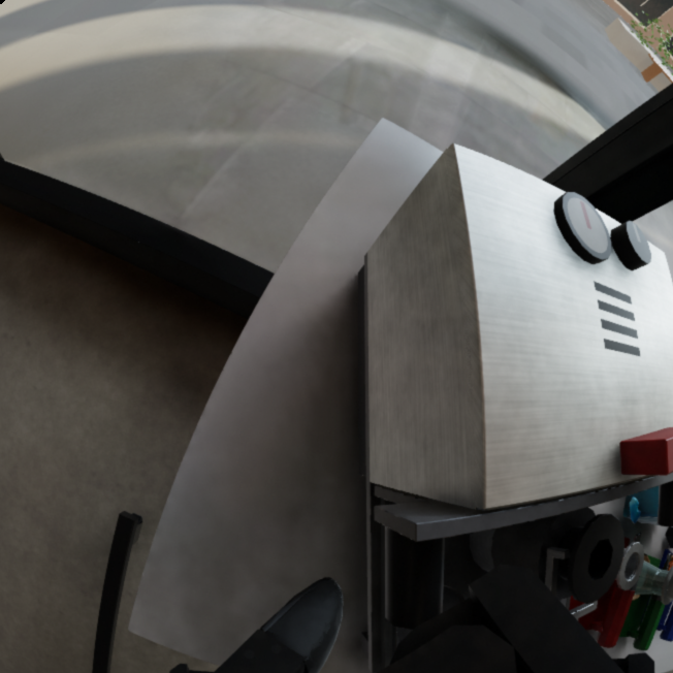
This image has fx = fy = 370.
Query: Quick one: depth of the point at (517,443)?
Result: 9.3 cm
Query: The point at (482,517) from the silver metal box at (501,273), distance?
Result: 7.3 cm
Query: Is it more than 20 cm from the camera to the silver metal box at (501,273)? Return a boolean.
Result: False
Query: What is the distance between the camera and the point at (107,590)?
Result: 57.0 cm
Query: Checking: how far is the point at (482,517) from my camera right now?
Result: 8.6 cm
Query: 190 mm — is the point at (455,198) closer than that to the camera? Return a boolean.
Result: True
